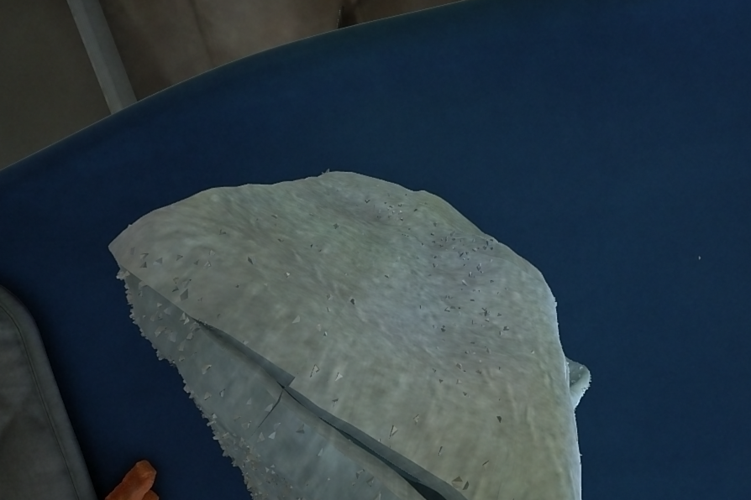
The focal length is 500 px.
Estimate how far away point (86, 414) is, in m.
0.258
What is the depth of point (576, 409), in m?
0.259
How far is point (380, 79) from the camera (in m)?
0.231
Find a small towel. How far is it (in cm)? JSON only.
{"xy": [413, 376], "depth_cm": 9.0}
